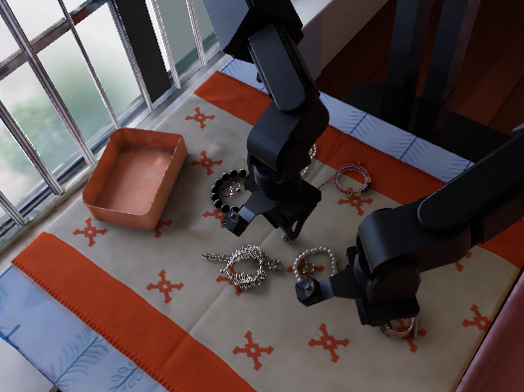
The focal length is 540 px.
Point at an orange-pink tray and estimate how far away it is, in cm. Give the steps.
Location: (120, 195)
Edges: (113, 223), (153, 130)
Size in pixels = √((153 - 113)² + (223 - 130)²) = 101 px
Actual size ≈ 18.8 cm
Depth = focal length · actual size / size in pixels = 540 · 18.8 / 101 = 100.5 cm
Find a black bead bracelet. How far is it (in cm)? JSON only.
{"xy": [232, 174], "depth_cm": 94.4}
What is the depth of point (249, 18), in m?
0.724
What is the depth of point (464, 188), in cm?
54.5
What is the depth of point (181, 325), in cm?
81.2
